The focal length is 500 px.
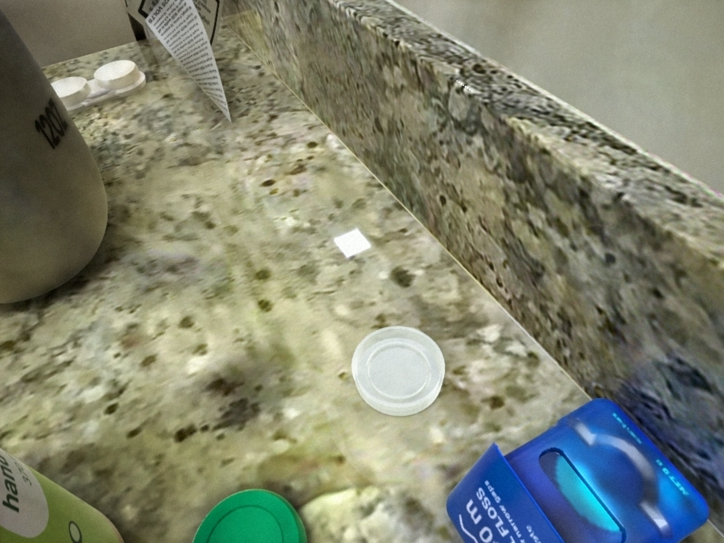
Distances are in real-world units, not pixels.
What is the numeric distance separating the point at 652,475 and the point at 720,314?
0.167 feet

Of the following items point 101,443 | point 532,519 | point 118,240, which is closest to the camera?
point 532,519

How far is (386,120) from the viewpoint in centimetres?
21.4

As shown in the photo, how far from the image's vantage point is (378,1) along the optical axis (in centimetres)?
20.6

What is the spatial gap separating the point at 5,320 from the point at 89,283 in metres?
0.034

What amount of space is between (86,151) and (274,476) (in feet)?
0.501

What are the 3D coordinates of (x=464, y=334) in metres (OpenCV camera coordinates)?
(0.039, 0.024, 0.187)

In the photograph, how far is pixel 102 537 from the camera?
0.131 m

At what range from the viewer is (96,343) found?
0.643ft

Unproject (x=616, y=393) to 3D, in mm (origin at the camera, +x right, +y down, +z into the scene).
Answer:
(78, 37, 153)

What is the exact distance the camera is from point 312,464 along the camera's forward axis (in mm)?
159

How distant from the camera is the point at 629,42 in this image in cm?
12.3

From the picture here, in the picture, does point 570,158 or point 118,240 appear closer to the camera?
point 570,158

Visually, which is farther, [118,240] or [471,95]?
[118,240]

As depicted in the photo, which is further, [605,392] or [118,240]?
[118,240]

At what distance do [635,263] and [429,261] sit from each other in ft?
0.315

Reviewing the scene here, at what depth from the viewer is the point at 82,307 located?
0.208 meters

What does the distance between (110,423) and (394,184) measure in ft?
0.498

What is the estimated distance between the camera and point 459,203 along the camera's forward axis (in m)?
0.189

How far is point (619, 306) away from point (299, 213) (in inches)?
5.83

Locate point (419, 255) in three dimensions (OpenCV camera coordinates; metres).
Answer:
(0.025, -0.007, 0.215)

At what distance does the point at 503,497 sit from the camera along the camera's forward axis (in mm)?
125

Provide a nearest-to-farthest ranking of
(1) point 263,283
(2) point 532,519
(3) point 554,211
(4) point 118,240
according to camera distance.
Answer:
(2) point 532,519 < (3) point 554,211 < (1) point 263,283 < (4) point 118,240
